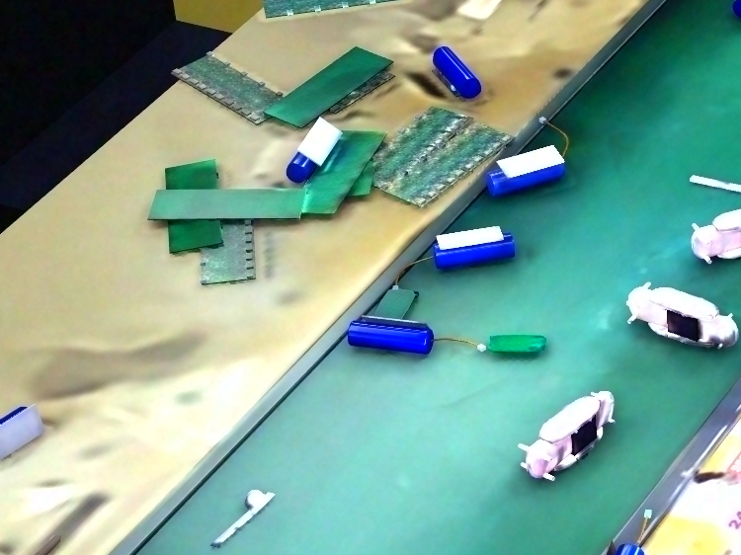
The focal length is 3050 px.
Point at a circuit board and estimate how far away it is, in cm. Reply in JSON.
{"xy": [235, 260], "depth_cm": 244.8}
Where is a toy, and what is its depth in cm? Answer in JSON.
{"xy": [730, 237], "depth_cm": 241.2}
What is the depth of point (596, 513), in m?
2.177
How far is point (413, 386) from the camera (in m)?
2.310
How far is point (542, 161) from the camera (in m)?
2.515
